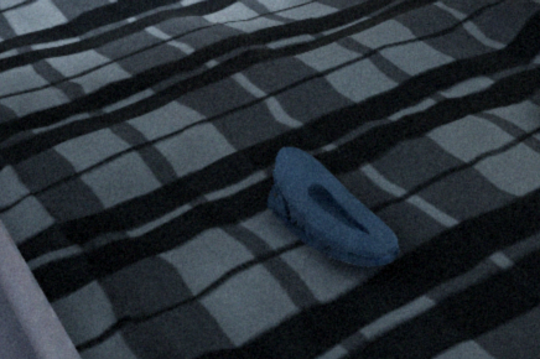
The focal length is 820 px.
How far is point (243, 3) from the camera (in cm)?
31.2
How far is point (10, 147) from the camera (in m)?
0.238
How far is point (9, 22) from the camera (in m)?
0.310
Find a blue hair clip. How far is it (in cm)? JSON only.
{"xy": [320, 222], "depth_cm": 18.6}
